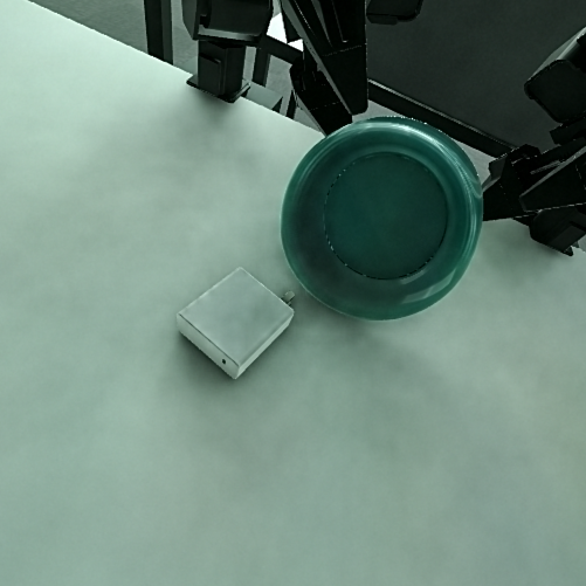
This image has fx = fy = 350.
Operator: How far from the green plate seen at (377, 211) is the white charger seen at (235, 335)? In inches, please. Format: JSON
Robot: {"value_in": 5.9}
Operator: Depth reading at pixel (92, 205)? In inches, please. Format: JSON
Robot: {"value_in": 12.3}
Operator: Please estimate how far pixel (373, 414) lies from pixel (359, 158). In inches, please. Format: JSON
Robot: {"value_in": 8.0}
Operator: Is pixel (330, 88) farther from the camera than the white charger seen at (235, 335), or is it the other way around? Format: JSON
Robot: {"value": "pixel (330, 88)"}
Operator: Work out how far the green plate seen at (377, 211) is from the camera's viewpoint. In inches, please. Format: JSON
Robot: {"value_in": 11.1}
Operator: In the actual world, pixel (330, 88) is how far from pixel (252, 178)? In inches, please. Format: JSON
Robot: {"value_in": 4.9}
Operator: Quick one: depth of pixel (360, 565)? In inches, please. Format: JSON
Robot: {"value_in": 8.4}
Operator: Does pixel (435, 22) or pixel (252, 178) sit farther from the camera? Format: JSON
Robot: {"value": "pixel (435, 22)"}
